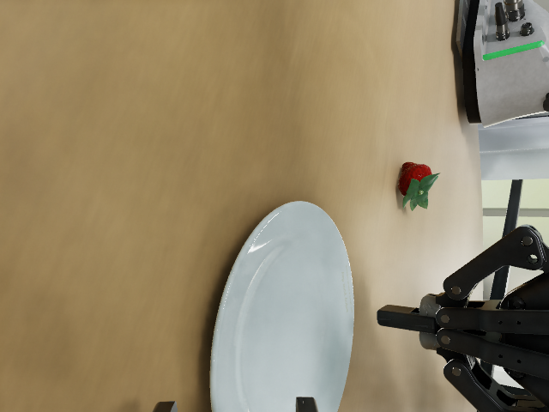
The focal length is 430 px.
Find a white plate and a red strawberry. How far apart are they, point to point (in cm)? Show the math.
White plate: pixel (262, 331), depth ≈ 22.7 cm
Red strawberry: pixel (422, 178), depth ≈ 40.4 cm
Difference in the image plane ≈ 17.1 cm
Depth difference = 40.4 - 22.7 = 17.7 cm
Distance = √(difference in the image plane² + depth difference²) = √(17.1² + 17.7²) = 24.6 cm
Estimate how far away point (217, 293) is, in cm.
20.2
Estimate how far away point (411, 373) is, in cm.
46.1
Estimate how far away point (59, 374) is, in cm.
13.9
